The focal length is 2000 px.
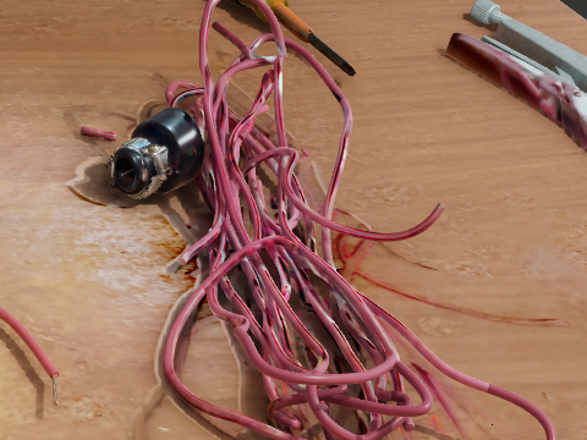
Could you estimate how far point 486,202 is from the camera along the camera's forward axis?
3.016 feet

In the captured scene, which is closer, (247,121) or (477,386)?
(477,386)

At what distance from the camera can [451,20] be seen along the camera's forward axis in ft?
3.60

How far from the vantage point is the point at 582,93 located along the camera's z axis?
1.02 m

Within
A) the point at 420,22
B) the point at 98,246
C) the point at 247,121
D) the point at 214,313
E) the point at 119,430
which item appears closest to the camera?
the point at 119,430

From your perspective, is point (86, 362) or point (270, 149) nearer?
point (86, 362)

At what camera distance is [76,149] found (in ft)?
2.89

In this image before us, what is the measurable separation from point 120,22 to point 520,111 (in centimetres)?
20.7

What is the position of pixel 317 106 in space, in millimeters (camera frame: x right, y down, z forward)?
(12, -55, 969)

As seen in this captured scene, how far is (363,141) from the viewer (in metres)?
0.95

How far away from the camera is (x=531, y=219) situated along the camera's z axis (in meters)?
0.91

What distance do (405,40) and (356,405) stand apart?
0.39 m

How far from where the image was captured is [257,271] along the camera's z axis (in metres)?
0.81

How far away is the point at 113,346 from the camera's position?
75.4 centimetres

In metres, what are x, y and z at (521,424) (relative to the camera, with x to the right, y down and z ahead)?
(0.088, 0.079, 0.765)

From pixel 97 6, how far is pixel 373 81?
145mm

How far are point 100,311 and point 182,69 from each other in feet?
0.75

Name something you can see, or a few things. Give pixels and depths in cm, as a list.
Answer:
- red wire (36, 352): 72.8 cm
- black round connector (142, 159): 83.8 cm
